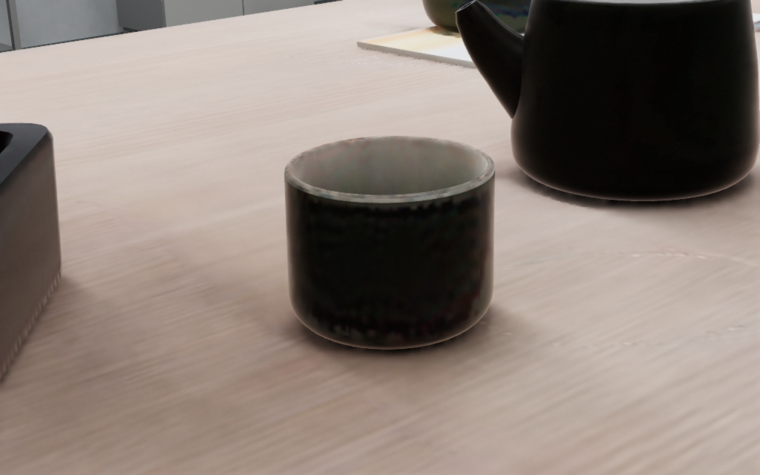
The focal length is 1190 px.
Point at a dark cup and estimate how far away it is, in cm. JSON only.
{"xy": [363, 273], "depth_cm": 30.2}
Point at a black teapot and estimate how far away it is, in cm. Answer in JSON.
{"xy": [580, 99], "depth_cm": 41.3}
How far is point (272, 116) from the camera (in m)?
0.55
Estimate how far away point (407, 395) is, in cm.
29.0
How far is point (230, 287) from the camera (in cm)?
35.9
